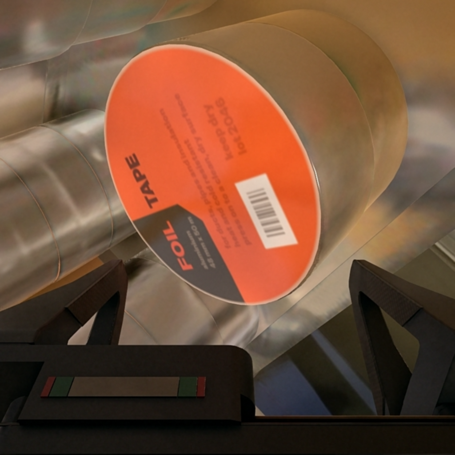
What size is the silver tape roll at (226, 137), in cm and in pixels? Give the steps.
Physical size: about 11.9 cm
Opposite edges: (210, 30), (277, 300)
Size in pixels = sqrt((277 - 210)^2 + (300 - 30)^2) = 278 px
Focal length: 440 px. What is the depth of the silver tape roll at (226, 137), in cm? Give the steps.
Depth = focal length * physical size / size in pixels = 440 * 11.9 / 278 = 18.8 cm
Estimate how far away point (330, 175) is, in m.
0.168
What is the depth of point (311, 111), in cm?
16.5
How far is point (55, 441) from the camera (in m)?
0.083
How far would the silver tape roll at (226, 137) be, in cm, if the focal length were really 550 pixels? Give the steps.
Depth = focal length * physical size / size in pixels = 550 * 11.9 / 278 = 23.5 cm
